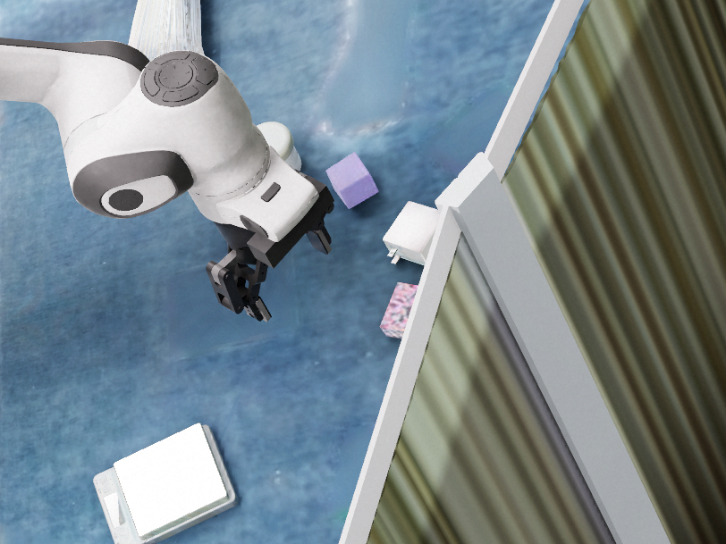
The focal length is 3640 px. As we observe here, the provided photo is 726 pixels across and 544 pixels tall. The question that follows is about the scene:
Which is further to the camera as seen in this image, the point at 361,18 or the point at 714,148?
the point at 361,18

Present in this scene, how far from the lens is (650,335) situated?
9.053ft

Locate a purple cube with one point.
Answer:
(359, 188)

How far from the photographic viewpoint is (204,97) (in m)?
3.33

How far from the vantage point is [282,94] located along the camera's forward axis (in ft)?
12.99

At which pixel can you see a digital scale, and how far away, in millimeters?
[142,494], 3680 millimeters

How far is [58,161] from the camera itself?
400.2cm

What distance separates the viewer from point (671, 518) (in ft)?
9.38

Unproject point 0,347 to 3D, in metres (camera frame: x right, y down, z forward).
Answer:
(-0.385, 0.081, 3.874)

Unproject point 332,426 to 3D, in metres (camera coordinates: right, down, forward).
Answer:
(-0.031, 0.156, 3.679)

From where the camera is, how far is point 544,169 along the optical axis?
2.55m

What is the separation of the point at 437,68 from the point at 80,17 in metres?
0.46

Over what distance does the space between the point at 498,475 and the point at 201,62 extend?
2.893 ft

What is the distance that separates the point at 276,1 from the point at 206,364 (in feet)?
1.58

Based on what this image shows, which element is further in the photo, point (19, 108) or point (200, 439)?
point (19, 108)

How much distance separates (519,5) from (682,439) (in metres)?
1.16

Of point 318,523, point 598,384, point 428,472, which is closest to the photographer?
point 428,472

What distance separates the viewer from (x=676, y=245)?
277.2 cm

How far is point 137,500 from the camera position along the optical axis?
12.065 feet
